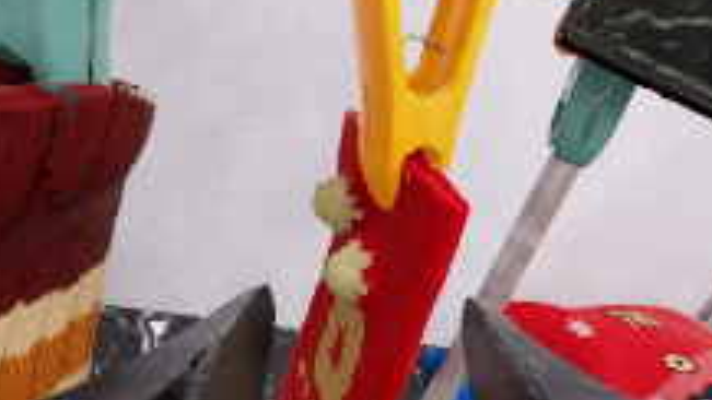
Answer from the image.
| the surface at [447, 244] distance from viewpoint | 0.104 meters |
| the surface at [339, 31] distance from viewpoint | 0.506 meters |
| the red sock located at [382, 349] camera depth | 0.123 meters |
| lens-to-surface at [651, 142] distance | 0.675 meters |
| depth reading for the surface at [214, 277] | 0.580 meters |
